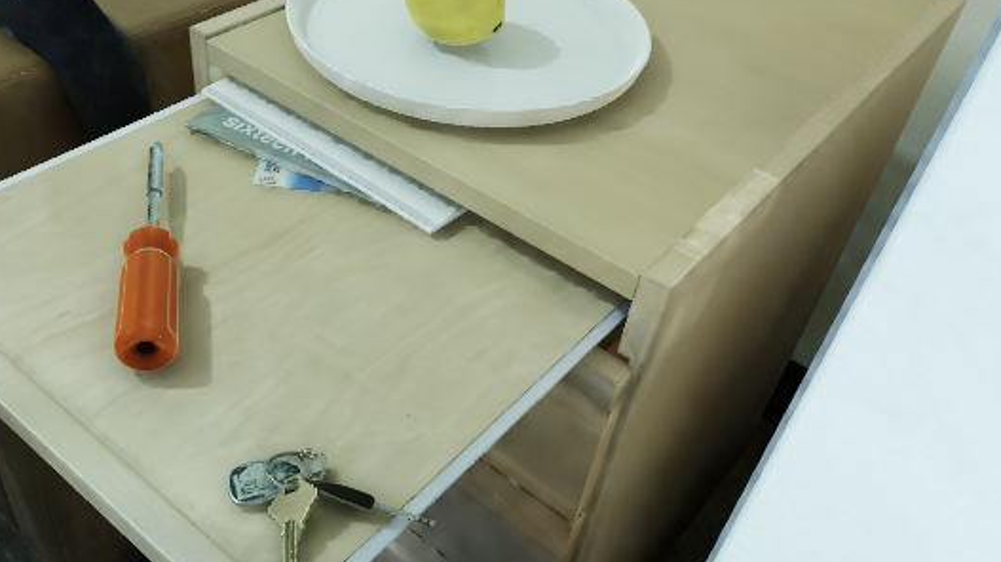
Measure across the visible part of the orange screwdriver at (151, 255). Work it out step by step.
Actual size ≈ 2.9 cm
Opposite edges: (123, 255), (178, 256)
Size in the image = √((178 − 123)² + (256 − 255)²) = 55 px
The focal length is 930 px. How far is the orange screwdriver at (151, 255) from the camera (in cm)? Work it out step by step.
Distance = focal length × actual size ÷ size in the image = 930 × 2.9 ÷ 55 = 49.0 cm
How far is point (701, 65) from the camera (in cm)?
69.2
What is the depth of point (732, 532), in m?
0.23
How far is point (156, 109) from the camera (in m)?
0.78
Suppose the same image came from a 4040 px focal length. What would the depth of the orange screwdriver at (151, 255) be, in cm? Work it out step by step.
Distance = focal length × actual size ÷ size in the image = 4040 × 2.9 ÷ 55 = 213.0 cm
